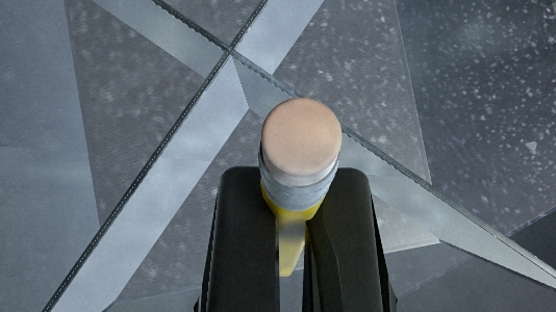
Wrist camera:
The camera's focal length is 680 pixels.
What's the depth to pixel x=313, y=175? (Unit: centimetres) Number only. 5.2
Depth of the yellow pencil @ x=314, y=160 from the viewer? (Unit: centimetres) Number only. 5.1
Depth to pixel x=245, y=247, please. (Unit: centimetres) Number only. 7.2
Camera distance of pixel x=363, y=306? (Unit: centimetres) Number only. 6.7
At what distance from the camera does pixel x=374, y=276 appear? (Unit: centimetres) Number only. 7.0
Tell me how far into the scene pixel x=222, y=302 sits, measured from the camera. (Unit: centimetres) Number only. 6.6
